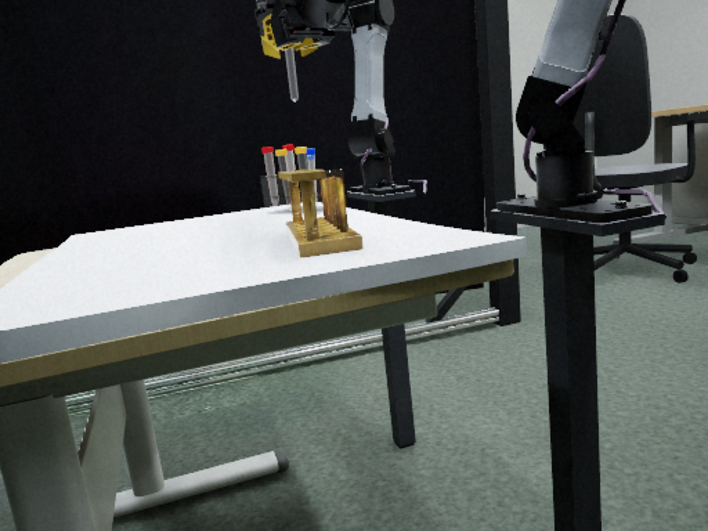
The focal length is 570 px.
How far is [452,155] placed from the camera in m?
2.184

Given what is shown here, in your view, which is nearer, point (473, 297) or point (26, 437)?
point (26, 437)

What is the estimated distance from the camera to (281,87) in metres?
1.950

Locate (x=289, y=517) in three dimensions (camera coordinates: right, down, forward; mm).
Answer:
(-129, 506, 1146)

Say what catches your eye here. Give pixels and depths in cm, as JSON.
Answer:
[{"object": "wooden tube rack", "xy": [332, 226], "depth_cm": 70.2}]

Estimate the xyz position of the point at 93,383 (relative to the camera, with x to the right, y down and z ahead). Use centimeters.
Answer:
(-21.5, 9.7, 47.1)

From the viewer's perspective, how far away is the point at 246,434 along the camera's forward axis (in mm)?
1518

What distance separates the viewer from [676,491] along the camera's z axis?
42.97 inches

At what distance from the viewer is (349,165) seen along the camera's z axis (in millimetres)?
2082

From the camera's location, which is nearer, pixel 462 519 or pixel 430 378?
pixel 462 519

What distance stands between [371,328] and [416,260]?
0.269 ft

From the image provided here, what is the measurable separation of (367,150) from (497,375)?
2.837 ft

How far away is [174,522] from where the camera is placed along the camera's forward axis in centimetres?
117.6

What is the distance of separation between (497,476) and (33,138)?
1.657m

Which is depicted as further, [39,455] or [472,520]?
[472,520]

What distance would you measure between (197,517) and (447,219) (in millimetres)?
1447

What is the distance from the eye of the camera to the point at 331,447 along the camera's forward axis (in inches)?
55.25

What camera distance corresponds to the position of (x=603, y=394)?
1.514 meters
